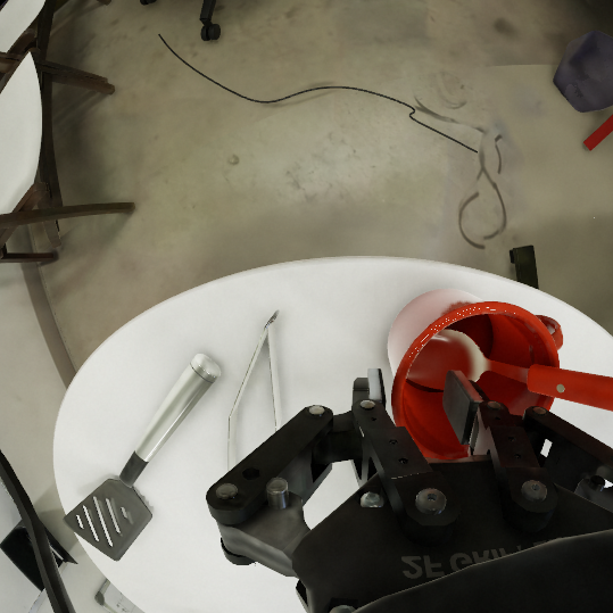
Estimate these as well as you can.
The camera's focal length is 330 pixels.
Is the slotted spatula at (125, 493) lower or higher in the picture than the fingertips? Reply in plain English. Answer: In the picture, the slotted spatula at (125, 493) appears lower than the fingertips.
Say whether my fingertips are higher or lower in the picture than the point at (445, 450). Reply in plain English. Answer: The fingertips are higher in the picture.
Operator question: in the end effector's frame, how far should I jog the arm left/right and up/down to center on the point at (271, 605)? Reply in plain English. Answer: To line the gripper up with the point at (271, 605) in its own frame, it should move 14.7 centimetres left and 38.7 centimetres down.
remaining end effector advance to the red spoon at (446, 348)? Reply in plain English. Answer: 4.9 centimetres from the fingertips.
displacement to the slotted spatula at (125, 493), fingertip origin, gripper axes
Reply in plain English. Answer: 27.3 centimetres left, 16.5 centimetres down and 5.1 centimetres forward to reach the slotted spatula.
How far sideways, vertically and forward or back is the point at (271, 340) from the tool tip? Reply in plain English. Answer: Looks like 8.4 centimetres left, 0.8 centimetres up and 5.0 centimetres forward.
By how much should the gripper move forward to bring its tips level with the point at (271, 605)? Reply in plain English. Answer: Close to 6.6 centimetres.
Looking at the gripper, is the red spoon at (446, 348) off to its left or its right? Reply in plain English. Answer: Right, that's it.
